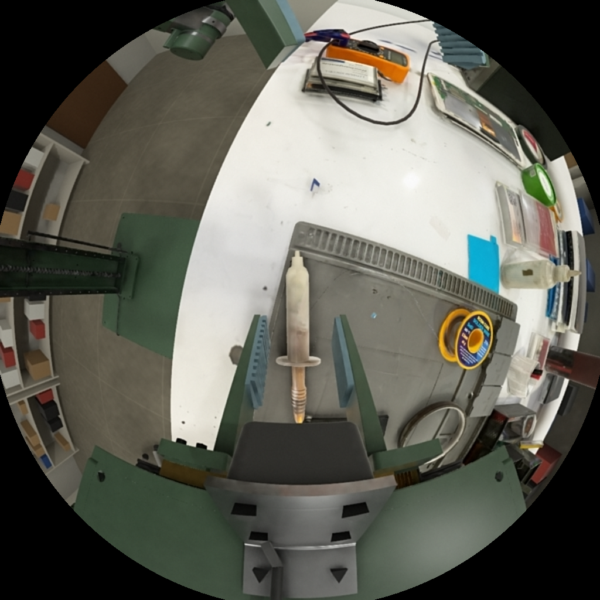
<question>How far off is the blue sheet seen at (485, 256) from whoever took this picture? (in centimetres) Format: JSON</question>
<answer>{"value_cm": 17.3}</answer>
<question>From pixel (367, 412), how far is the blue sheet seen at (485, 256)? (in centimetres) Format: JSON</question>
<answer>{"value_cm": 23.0}</answer>
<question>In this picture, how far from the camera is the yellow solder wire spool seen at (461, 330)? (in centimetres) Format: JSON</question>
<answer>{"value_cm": 14.7}</answer>
